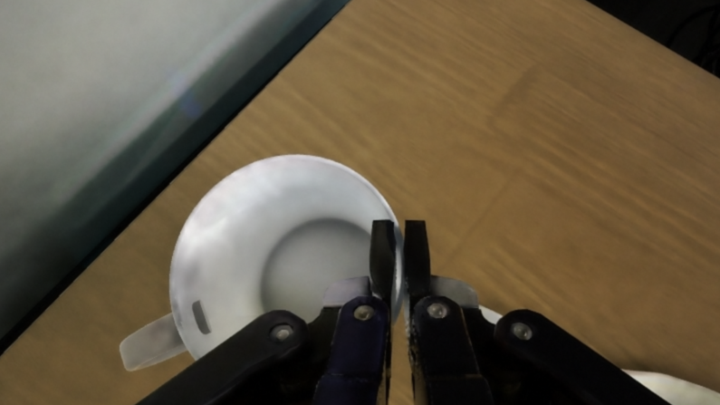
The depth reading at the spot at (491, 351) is 10.3 cm.
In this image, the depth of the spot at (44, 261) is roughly 35.0 cm.
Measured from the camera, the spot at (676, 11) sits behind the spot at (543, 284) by 85.6 cm.
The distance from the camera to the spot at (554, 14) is 27.4 cm.
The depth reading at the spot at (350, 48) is 28.0 cm.
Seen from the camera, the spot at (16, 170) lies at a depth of 27.8 cm.
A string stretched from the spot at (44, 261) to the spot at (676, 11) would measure 137.5 cm.
